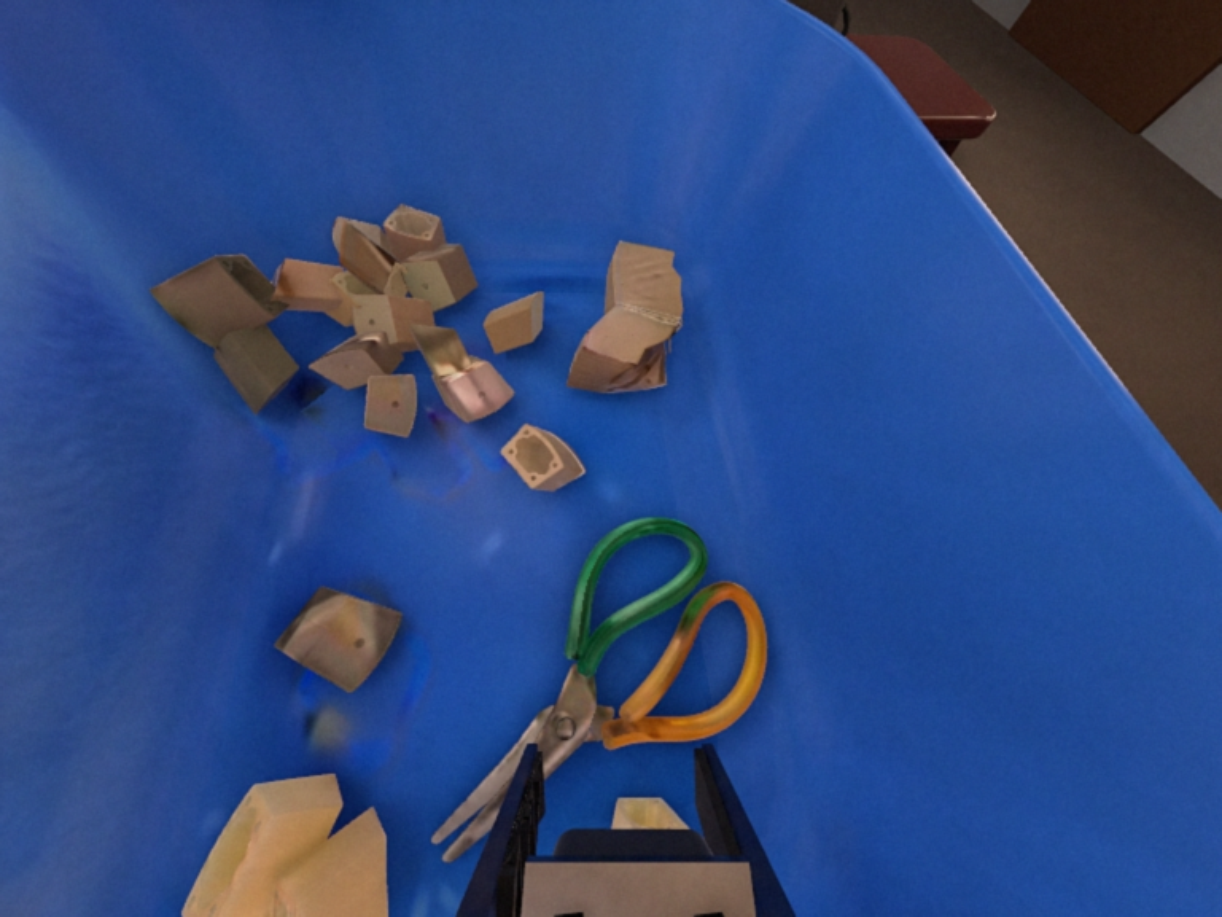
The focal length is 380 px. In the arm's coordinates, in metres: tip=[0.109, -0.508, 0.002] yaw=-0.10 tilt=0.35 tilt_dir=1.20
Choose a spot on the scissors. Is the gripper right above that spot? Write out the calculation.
Scissors: pixel (581, 720)
Spot straight below the gripper: (605, 732)
Gap right in the image ≈ -0.013 m
Gap up in the image ≈ 0.005 m
Image right, in the arm's axes = (cos(yaw), sin(yaw)) = (cos(-0.10), sin(-0.10)) = (0.995, -0.100)
Image up, in the arm's axes = (-sin(yaw), cos(yaw)) = (0.100, 0.995)
Move = gap right × image right + gap up × image up = -0.013 × (0.995, -0.100) + 0.005 × (0.100, 0.995) = (-0.012, 0.006) m
Goal = tip + move = (0.109, -0.508) + (-0.012, 0.006) = (0.097, -0.502) m
Distance to move = √((-0.012)² + 0.006²) = 0.013 m
Lined up (within 0.02 m)? 0.013 < 0.02, so yes
